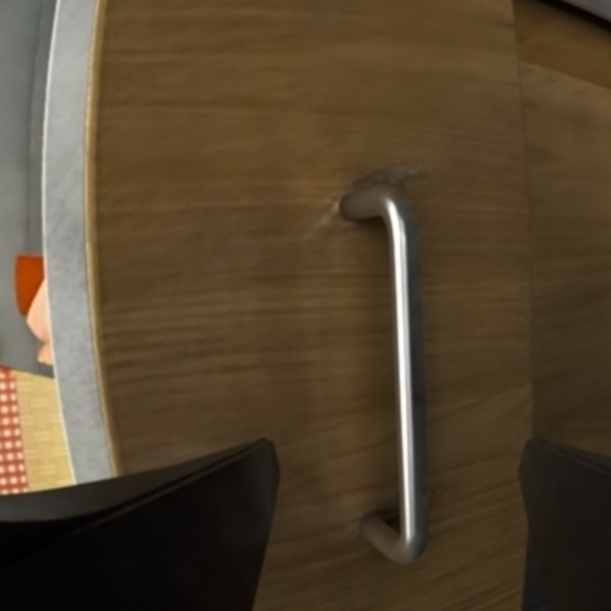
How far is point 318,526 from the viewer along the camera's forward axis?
15.6 centimetres

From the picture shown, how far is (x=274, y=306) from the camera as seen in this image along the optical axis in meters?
0.15

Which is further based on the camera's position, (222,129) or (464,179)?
(464,179)

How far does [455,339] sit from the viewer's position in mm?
170

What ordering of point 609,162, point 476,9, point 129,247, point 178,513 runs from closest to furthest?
point 178,513, point 129,247, point 476,9, point 609,162

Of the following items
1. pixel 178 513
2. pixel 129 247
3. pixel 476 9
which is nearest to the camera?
pixel 178 513

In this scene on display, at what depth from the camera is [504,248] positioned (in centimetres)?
17.6

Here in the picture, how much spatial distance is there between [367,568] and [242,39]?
17.1 cm

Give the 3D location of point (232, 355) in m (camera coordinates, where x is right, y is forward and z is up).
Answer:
(-0.020, 0.143, -0.013)

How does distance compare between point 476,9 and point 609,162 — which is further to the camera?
point 609,162

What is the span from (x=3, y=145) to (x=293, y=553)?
0.93 metres

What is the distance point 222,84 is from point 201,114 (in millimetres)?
11

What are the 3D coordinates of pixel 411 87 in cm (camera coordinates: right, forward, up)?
(3.3, 15.8, 7.1)

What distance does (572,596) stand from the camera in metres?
0.07

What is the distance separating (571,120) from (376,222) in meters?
0.45

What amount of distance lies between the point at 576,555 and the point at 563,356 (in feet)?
1.60

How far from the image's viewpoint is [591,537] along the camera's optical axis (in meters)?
0.06

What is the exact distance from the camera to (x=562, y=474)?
0.245 feet

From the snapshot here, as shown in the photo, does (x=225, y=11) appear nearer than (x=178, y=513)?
No

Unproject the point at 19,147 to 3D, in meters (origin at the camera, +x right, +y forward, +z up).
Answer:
(-0.524, 0.832, 0.274)

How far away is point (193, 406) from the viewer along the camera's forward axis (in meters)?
0.14

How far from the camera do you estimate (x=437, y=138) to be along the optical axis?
0.534 ft

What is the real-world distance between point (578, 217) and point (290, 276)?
45.9 cm
